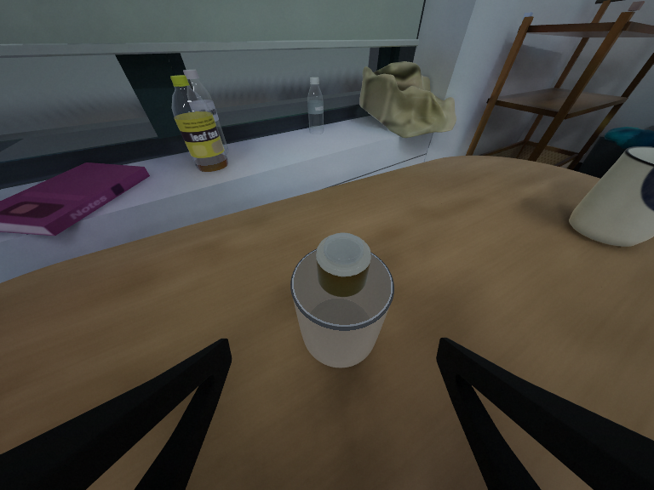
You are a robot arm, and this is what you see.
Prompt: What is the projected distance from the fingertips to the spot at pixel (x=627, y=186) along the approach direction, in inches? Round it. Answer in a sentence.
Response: The spot at pixel (x=627, y=186) lies ahead of the gripper tips, along the gripper axis, by 6 in.

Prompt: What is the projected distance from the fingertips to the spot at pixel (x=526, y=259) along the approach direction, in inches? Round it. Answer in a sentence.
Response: The spot at pixel (x=526, y=259) lies ahead of the gripper tips, along the gripper axis, by 6 in.

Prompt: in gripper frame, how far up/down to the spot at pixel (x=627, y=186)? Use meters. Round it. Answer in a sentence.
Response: The up/down offset of the spot at pixel (x=627, y=186) from the tool axis, in the end effector's frame, is 0.07 m up.

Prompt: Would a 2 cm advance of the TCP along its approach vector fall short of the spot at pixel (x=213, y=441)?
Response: Nope

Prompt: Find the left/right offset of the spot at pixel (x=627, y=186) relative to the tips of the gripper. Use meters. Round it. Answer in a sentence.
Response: Measured sideways from the fingers, the position of the spot at pixel (x=627, y=186) is 0.33 m to the right.

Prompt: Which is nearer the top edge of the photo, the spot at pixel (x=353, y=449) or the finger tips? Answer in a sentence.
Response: The finger tips are nearer the top of the photo than the spot at pixel (x=353, y=449).

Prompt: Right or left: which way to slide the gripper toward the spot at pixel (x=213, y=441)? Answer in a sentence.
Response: In this image, the spot at pixel (x=213, y=441) sits on the gripper's left.

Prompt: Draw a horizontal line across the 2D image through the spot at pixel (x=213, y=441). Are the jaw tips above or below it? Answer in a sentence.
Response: The jaw tips appear above the spot at pixel (x=213, y=441) in the 2D image.

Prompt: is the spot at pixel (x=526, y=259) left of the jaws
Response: Nope

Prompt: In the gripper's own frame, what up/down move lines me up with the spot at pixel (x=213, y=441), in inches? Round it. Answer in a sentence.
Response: In the gripper's own frame, the vertical correction needed to align with the spot at pixel (x=213, y=441) is 3 in down.

